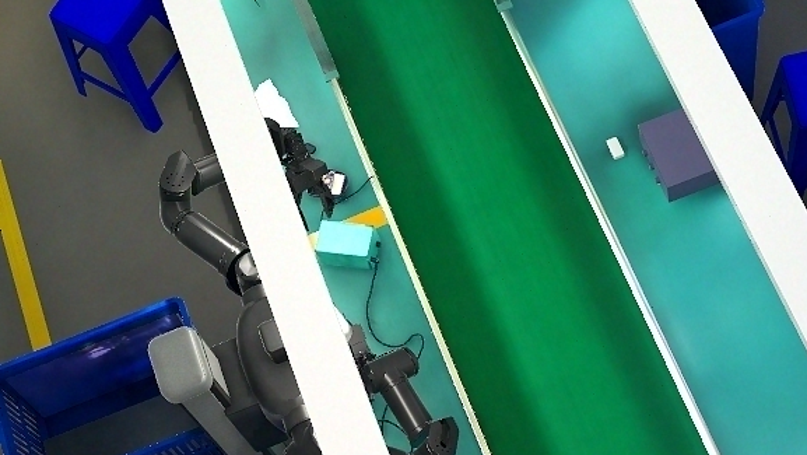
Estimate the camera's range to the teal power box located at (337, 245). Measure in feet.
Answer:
15.0
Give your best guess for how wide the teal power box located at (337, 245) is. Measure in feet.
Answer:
0.6
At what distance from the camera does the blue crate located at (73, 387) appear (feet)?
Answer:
16.6
